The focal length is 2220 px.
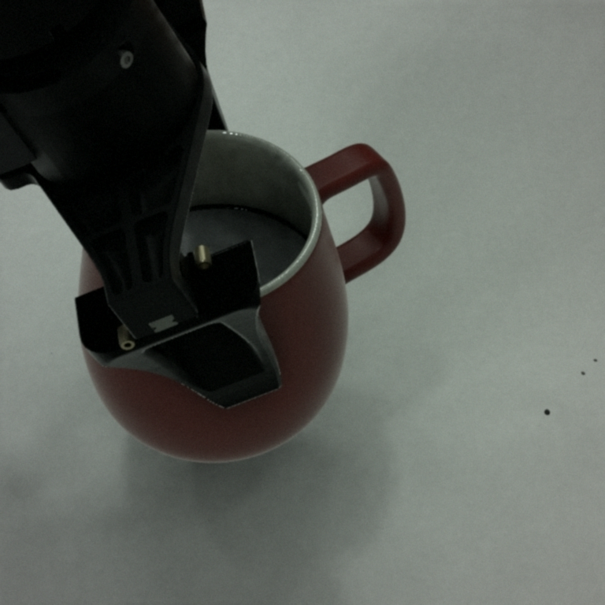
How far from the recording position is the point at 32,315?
0.839 m

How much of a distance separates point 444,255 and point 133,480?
0.506ft

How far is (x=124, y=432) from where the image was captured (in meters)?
0.802

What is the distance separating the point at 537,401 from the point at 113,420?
154mm

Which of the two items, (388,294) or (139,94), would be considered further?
(388,294)

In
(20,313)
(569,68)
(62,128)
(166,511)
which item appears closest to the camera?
(62,128)

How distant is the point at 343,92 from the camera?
91.1 cm

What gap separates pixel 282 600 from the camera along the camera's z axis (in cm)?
75.5

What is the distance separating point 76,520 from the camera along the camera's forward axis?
77.9 centimetres

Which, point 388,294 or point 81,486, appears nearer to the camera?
point 81,486

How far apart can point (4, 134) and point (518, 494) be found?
24.6cm

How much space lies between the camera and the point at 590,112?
90.0 cm

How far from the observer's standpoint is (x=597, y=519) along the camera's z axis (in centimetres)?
77.3

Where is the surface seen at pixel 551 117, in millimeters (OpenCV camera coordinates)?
(100, -75, 899)

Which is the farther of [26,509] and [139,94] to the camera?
[26,509]

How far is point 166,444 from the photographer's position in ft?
2.407

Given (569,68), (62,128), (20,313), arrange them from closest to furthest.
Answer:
(62,128)
(20,313)
(569,68)

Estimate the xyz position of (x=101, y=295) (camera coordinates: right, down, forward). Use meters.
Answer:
(-0.059, -0.002, 0.654)

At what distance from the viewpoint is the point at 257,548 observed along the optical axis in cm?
76.9

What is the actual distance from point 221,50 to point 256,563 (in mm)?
255

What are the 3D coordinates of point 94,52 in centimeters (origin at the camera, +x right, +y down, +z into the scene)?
(-5.7, -6.9, 61.6)

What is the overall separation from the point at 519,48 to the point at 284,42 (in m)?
0.098

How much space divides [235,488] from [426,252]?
130 millimetres
